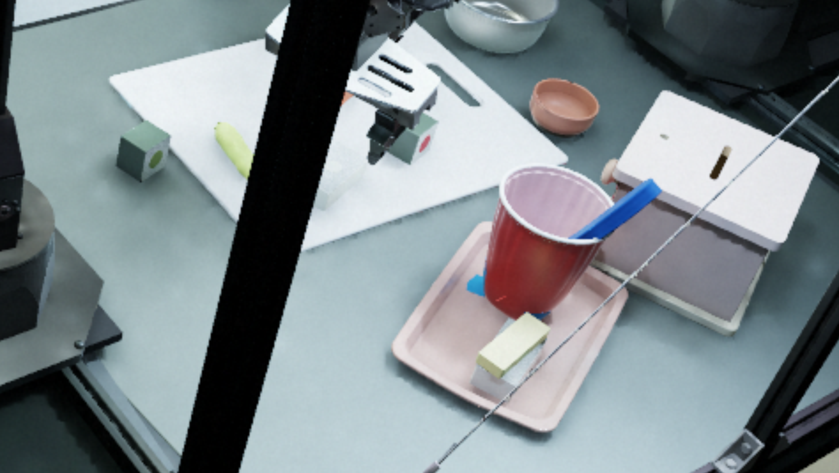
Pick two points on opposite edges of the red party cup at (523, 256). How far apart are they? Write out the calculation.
True size: about 13.1 cm
Endpoints: (493, 304), (577, 173)
Size in the image = sqrt((577 - 493)^2 + (304 - 173)^2) = 156 px
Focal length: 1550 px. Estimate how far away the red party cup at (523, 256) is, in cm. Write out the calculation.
Depth = focal length * true size / size in the image = 1550 * 13.1 / 156 = 130.2 cm
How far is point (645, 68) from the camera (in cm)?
165.7
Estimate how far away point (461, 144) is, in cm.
148.7
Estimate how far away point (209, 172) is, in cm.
139.0
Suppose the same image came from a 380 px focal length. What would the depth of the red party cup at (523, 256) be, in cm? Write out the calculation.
Depth = focal length * true size / size in the image = 380 * 13.1 / 156 = 31.9 cm
